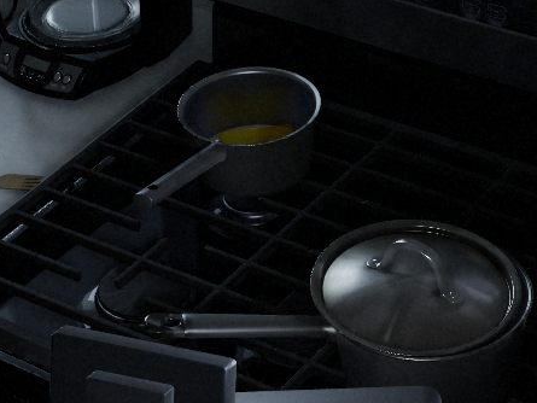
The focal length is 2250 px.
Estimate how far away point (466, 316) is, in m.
2.063
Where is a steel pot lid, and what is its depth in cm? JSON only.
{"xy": [359, 288], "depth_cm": 209.5}
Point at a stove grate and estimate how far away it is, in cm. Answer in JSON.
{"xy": [472, 152], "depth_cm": 246.8}
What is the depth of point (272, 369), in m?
2.281
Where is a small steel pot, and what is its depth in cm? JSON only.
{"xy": [293, 159], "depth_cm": 241.7}
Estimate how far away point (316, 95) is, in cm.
244.7
